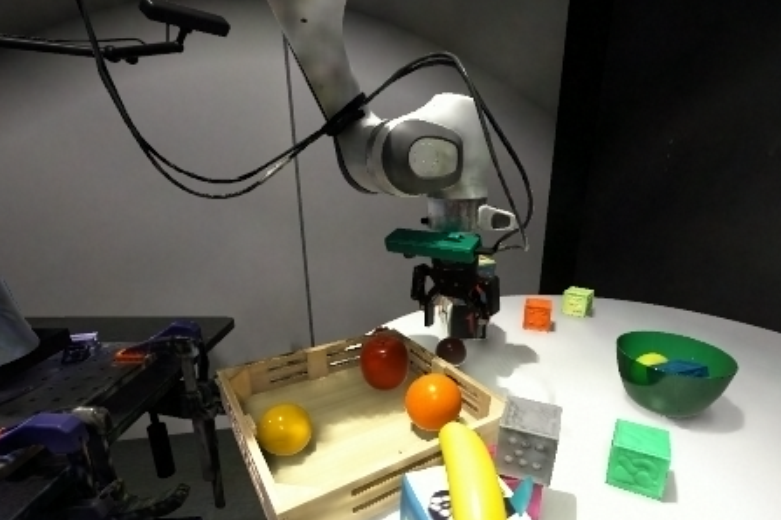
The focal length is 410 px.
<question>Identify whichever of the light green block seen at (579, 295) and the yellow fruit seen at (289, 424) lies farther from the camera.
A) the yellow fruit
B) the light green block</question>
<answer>B) the light green block</answer>
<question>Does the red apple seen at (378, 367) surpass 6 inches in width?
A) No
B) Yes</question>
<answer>A) No</answer>
